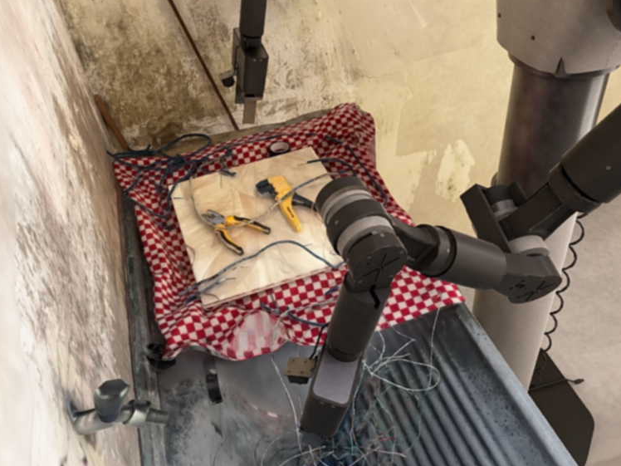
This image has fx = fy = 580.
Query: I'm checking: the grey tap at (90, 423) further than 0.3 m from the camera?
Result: yes
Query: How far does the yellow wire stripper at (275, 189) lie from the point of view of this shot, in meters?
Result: 1.170
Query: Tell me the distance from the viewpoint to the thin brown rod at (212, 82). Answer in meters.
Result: 1.439
